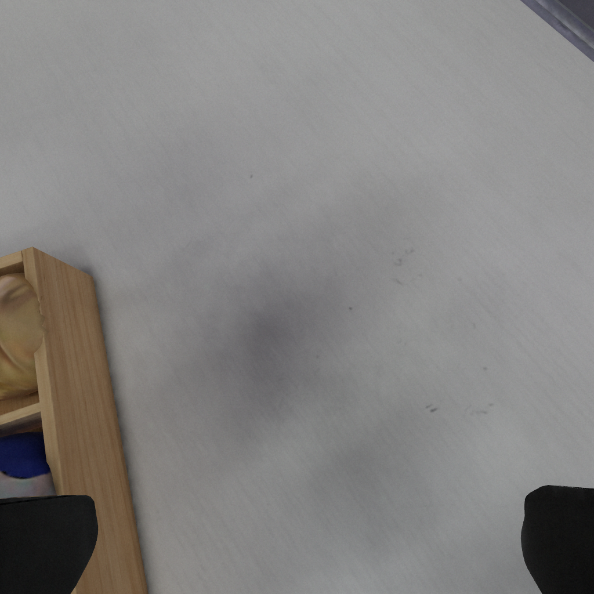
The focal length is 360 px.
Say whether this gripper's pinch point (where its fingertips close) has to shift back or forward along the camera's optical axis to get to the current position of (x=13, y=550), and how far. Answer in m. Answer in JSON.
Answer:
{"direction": "back", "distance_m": 0.018}

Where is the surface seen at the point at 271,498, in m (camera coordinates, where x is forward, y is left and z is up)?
(0.190, 0.014, -0.108)

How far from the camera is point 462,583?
175mm

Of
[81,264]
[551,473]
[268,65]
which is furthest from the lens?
[268,65]

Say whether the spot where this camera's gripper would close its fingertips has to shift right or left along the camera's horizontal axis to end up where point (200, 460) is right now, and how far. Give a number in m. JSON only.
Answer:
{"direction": "left", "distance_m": 0.056}

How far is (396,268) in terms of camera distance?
21.3 centimetres

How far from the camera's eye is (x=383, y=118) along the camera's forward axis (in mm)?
236

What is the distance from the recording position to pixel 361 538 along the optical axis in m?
0.18

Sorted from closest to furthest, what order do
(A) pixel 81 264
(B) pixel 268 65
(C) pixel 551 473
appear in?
1. (C) pixel 551 473
2. (A) pixel 81 264
3. (B) pixel 268 65

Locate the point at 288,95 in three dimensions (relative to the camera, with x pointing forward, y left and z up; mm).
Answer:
(246, 6, 140)

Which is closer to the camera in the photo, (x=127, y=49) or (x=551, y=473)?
(x=551, y=473)

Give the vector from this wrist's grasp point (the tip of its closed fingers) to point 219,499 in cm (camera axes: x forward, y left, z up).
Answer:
(11.8, 4.5, -7.1)

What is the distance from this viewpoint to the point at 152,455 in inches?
7.89

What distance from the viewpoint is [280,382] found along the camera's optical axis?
203 mm

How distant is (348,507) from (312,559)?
3.1 centimetres

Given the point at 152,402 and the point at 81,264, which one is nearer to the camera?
the point at 152,402

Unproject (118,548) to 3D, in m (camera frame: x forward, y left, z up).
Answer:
(0.172, 0.087, -0.122)

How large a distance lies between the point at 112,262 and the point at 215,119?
120 mm

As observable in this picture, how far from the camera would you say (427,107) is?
235 millimetres

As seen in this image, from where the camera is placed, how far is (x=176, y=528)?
0.19 metres

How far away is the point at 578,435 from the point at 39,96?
16.22 inches

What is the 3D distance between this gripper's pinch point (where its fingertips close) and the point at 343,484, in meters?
0.13

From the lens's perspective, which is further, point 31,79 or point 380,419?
point 31,79

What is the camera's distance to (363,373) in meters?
0.20

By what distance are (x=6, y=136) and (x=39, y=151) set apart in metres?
0.03

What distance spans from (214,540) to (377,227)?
0.648 feet

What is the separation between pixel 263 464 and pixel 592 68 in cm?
32.2
